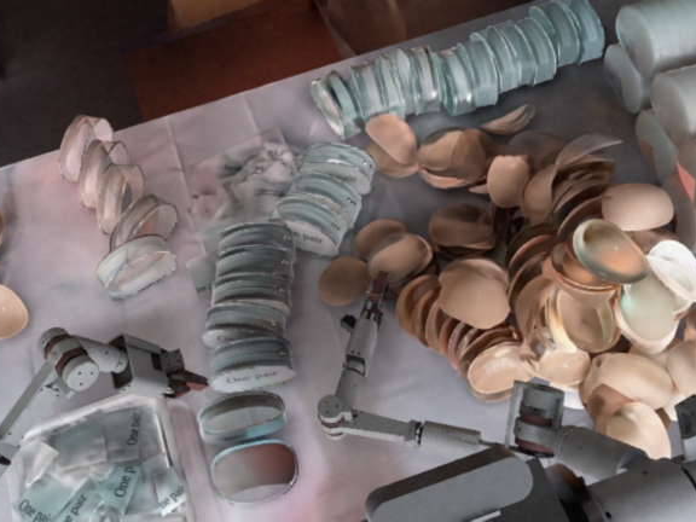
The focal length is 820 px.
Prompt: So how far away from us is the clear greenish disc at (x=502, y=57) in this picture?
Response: The camera is 1.86 m from the clear greenish disc at (x=502, y=57).

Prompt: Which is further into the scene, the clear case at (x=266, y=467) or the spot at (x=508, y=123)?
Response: The spot at (x=508, y=123) is further away.

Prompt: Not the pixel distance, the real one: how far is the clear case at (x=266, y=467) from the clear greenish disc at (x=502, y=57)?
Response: Just about 1.04 m.

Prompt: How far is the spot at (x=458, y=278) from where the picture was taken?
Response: Around 1.58 m.

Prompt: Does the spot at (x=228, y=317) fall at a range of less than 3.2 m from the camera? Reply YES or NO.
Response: YES

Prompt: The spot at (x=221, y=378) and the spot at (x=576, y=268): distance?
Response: Just about 0.68 m.

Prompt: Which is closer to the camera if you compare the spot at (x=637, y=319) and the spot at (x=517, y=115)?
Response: The spot at (x=637, y=319) is in front.

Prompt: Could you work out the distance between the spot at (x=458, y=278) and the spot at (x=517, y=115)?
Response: ~0.52 m

